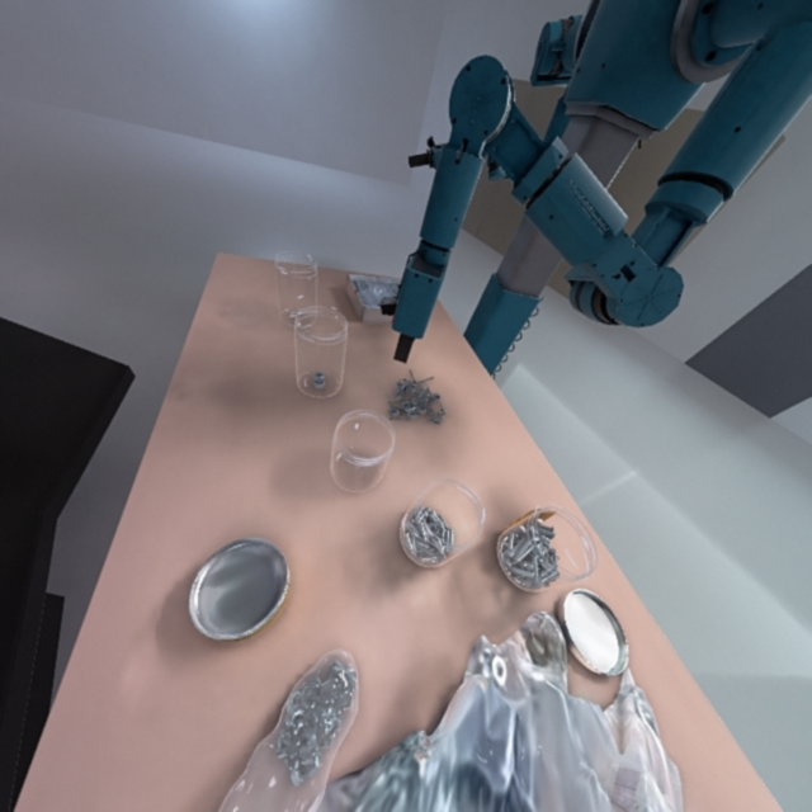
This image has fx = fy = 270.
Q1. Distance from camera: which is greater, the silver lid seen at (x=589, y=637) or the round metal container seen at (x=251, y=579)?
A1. the silver lid

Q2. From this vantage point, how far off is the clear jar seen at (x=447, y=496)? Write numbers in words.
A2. three hundred seventy-two millimetres

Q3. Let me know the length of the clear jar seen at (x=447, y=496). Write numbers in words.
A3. one hundred seventeen millimetres

